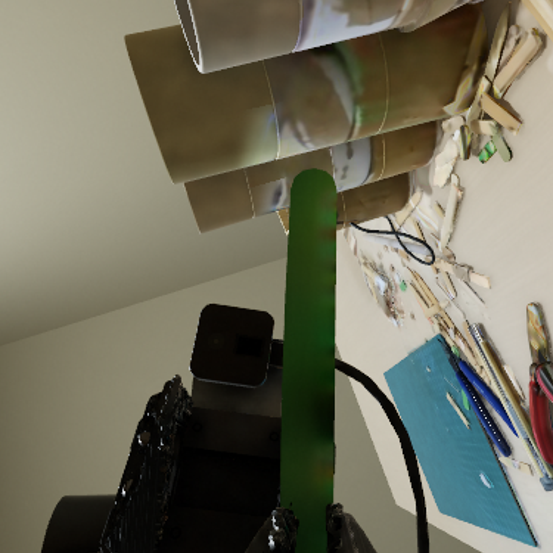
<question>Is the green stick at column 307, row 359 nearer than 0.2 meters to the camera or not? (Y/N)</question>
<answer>Y</answer>
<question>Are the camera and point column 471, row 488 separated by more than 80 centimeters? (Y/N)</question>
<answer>N</answer>
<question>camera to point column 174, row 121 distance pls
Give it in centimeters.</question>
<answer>It's roughly 28.3 centimeters from the lens.</answer>
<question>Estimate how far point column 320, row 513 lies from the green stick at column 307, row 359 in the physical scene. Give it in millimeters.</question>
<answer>It comes to 28 millimeters.</answer>
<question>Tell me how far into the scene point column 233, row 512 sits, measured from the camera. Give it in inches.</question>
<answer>Approximately 8.8 inches.</answer>
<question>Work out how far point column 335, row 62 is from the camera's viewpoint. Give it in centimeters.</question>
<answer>That's 28.8 centimeters.</answer>
